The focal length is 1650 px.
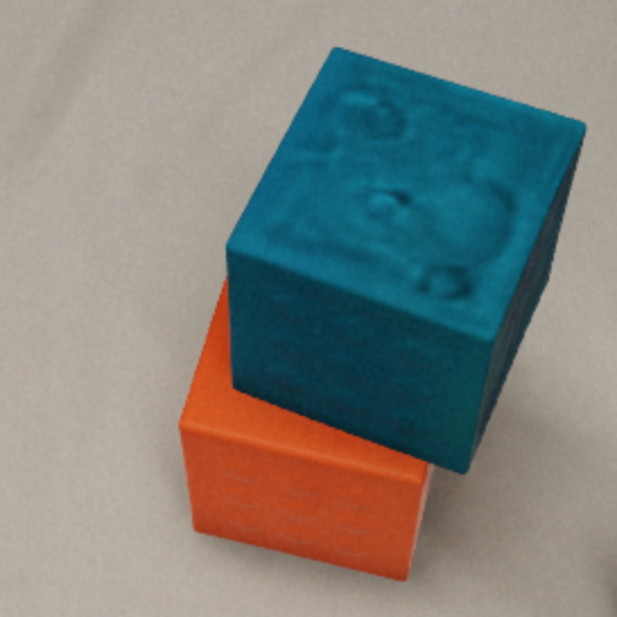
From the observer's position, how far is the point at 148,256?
1.455 ft

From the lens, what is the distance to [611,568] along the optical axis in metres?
0.396

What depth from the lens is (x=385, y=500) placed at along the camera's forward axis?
357mm

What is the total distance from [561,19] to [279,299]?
203 mm

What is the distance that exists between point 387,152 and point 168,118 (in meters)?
0.158

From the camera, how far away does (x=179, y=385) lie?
0.422 m

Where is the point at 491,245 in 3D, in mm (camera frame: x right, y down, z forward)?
(34, -12, 312)

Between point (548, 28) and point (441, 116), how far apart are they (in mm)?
170

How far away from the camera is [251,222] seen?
1.032 ft

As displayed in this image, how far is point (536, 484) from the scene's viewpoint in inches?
16.04

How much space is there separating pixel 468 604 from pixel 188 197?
5.44 inches

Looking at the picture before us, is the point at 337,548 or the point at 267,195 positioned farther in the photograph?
the point at 337,548

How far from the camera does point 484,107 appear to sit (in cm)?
32.9

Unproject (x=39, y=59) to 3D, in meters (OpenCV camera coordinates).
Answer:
(-0.079, -0.073, 0.481)

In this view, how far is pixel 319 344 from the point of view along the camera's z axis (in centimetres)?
32.8
